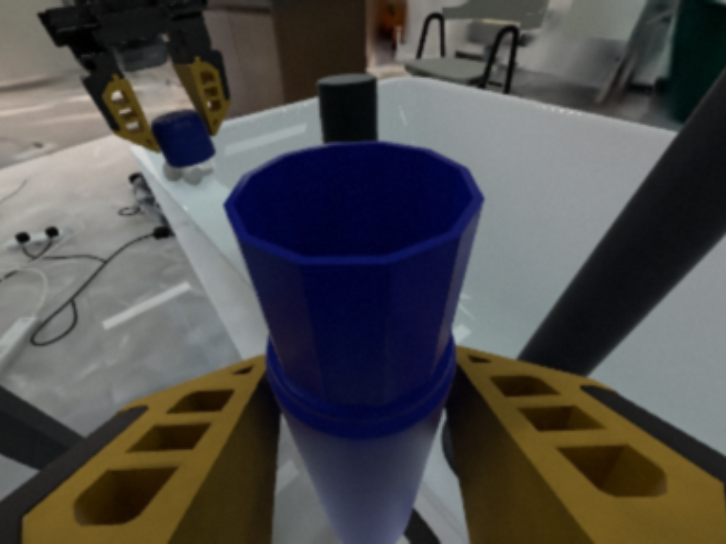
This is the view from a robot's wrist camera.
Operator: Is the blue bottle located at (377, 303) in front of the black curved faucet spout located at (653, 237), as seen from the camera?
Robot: yes
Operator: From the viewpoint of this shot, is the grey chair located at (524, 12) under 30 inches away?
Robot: no
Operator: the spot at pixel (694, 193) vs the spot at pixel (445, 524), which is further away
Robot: the spot at pixel (445, 524)
